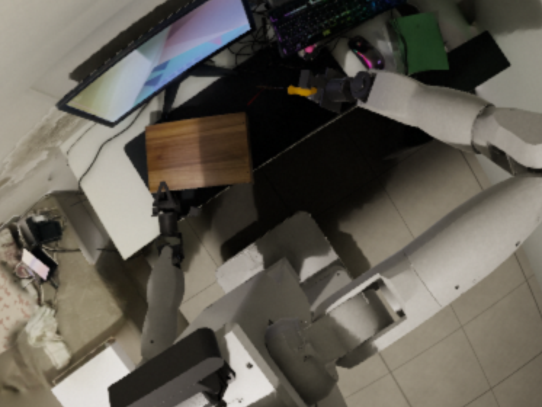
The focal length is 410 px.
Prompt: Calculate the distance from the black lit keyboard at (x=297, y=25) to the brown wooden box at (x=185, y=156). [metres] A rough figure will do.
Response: My estimate is 0.5 meters.

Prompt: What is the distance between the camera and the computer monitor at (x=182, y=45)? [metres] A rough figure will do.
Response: It's roughly 1.0 meters from the lens.

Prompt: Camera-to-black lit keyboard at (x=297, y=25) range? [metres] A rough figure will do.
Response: The camera is 1.1 meters from the black lit keyboard at (x=297, y=25).

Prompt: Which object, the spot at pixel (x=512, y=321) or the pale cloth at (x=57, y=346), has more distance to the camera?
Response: Looks like the spot at pixel (x=512, y=321).

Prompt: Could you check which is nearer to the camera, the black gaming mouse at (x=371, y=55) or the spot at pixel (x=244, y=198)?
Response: The black gaming mouse at (x=371, y=55) is closer to the camera.

